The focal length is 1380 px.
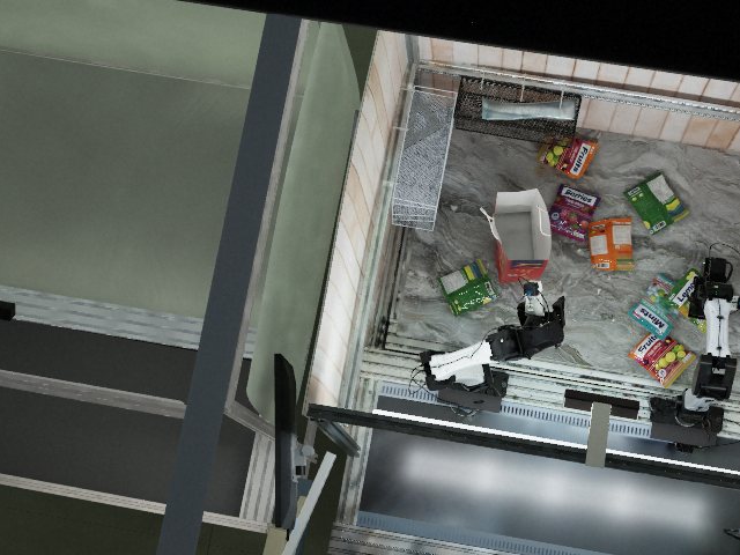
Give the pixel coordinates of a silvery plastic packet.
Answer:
(568,111)

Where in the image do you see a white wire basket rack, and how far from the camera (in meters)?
[433,148], 3.682 meters

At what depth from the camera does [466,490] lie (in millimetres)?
3876

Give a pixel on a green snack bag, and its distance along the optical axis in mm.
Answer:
(653,202), 3967 mm

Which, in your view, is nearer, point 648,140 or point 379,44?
point 379,44

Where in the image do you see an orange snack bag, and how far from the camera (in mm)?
(608,243), 3952 mm

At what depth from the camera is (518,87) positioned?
3.711m

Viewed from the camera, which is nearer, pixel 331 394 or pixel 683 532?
pixel 331 394

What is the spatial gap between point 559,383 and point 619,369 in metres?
0.175

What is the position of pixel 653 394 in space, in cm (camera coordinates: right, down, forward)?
(79.5, 32.9, 384.4)

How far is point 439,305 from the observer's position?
13.071 feet

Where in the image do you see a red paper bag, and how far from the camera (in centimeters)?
(525, 252), 399.5 centimeters

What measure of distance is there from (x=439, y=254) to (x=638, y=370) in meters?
0.660

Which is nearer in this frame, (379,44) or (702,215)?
(379,44)

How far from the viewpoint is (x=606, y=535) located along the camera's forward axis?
382.4cm

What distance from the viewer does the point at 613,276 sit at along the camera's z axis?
3.965 meters

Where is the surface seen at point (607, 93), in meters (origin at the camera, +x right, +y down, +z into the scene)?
(0.638, -0.495, 3.688)

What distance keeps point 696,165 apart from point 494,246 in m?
0.638

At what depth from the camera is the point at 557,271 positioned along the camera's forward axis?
398.0 cm

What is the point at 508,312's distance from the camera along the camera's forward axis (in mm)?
3966

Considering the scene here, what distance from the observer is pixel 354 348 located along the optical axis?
3.532m

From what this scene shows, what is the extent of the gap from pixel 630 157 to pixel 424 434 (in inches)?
56.29
